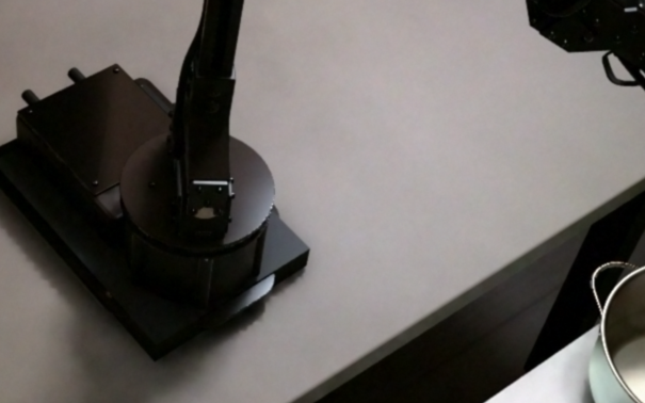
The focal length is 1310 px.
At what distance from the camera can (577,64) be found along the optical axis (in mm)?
1110

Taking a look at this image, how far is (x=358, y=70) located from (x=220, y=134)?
0.999 feet

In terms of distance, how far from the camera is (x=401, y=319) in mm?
919

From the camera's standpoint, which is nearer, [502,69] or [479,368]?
[502,69]

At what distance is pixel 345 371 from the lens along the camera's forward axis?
0.892 meters

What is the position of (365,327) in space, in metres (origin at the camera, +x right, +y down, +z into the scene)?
(0.030, 0.088, 0.910)

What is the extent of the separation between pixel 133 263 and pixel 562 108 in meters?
0.401

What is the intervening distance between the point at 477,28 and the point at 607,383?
18.50 inches

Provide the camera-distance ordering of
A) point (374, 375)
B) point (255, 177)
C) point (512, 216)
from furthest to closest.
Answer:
point (374, 375) → point (512, 216) → point (255, 177)

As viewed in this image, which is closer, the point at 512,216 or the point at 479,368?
the point at 512,216

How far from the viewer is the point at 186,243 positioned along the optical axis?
2.701ft

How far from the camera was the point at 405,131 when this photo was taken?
3.390ft

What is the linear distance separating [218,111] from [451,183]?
27.8 centimetres

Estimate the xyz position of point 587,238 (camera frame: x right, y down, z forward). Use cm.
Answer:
(25.3, 3.5, 125.3)

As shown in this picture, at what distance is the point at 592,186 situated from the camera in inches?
40.31

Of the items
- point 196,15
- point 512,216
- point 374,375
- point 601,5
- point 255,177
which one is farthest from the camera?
point 374,375

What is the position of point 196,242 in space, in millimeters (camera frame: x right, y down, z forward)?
(-79, 26, 825)

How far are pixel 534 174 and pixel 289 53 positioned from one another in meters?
0.222

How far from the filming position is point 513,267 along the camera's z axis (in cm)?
97.4

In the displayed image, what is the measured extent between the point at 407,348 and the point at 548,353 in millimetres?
153

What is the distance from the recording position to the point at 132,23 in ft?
3.503

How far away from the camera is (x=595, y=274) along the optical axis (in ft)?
2.493

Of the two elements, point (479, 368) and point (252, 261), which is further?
point (479, 368)
